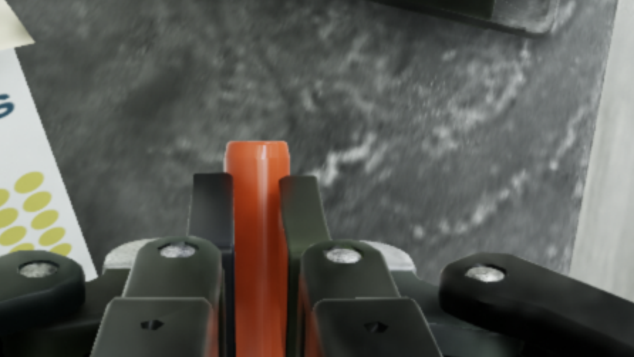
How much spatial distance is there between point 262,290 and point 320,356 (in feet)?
0.227

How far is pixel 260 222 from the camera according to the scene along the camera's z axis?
0.567 feet

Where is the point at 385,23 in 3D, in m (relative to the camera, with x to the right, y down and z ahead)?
(0.030, -0.069, 0.434)

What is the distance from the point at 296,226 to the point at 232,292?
1.5 centimetres

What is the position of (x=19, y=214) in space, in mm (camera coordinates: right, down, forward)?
(-95, 11, 306)

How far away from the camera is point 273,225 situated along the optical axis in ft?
0.570

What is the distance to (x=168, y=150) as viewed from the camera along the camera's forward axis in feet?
1.303

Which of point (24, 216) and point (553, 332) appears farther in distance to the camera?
point (24, 216)

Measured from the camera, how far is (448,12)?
0.429 m

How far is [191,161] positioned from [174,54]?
2.19 inches

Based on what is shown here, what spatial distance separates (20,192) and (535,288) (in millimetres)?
209

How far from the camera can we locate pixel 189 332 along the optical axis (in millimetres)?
102

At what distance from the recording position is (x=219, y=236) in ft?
0.476

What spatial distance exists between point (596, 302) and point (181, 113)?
30.1 centimetres

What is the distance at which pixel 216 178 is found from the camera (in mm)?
172

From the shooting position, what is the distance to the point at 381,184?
15.44 inches

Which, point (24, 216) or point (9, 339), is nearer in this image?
point (9, 339)

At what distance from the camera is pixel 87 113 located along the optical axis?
15.95 inches

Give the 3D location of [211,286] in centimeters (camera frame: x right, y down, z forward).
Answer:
(-1.3, 1.4, 12.2)

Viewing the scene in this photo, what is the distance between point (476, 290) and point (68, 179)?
0.948ft
